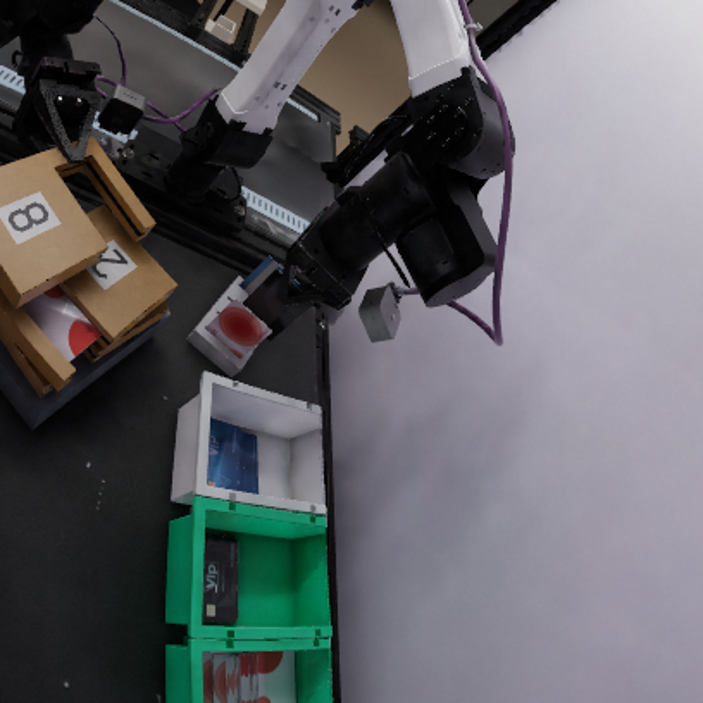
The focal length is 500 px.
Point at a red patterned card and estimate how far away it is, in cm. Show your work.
Position in the image: (236, 333)
Opposite edges: (221, 311), (255, 346)
Size in the image = √((255 - 221)² + (346 - 311)²) = 49 px
Real size ≈ 5.3 cm
Depth = focal length · real size / size in the image = 500 · 5.3 / 49 = 54.1 cm
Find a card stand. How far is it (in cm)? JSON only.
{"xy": [204, 338], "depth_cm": 54.3}
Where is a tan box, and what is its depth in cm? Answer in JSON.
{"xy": [26, 199], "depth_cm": 34.2}
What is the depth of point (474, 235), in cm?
35.0
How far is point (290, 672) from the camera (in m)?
0.41
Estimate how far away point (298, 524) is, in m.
0.44
